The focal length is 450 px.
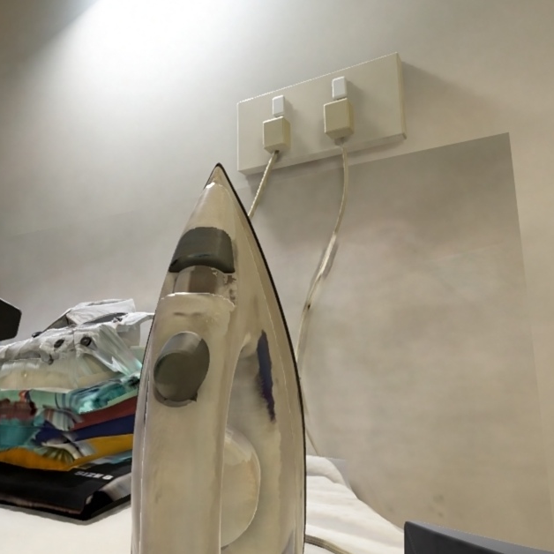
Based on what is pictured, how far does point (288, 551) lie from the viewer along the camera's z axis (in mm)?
217

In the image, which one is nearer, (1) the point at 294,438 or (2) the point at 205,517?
(2) the point at 205,517

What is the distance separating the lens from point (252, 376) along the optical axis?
196mm

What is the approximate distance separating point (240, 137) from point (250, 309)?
1.904 ft

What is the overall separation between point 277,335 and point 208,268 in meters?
0.066

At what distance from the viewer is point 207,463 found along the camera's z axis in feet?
0.446

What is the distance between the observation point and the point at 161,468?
0.132 meters

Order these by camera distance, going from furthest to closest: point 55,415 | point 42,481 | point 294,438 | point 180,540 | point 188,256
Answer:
point 55,415, point 42,481, point 294,438, point 188,256, point 180,540

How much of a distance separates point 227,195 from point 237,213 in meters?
0.013

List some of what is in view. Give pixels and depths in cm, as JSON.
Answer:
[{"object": "folded cream shirt", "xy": [84, 372], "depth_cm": 52.8}, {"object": "folded navy shirt", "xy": [26, 435], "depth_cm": 53.5}, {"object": "white steam iron", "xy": [211, 487], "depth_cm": 13.7}, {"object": "folded mint shirt", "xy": [123, 391], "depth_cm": 54.4}]

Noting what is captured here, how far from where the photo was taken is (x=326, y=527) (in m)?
0.425

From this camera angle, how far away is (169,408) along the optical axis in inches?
5.39

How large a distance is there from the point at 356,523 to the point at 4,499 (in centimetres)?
37.2

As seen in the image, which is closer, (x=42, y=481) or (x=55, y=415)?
(x=42, y=481)

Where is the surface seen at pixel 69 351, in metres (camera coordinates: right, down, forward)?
(-0.247, 0.088, 0.527)

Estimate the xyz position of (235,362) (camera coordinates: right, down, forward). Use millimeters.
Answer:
(-16, 31, 167)

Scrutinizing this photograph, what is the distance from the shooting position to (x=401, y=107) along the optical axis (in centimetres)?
60.4

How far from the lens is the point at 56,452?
51.2 centimetres
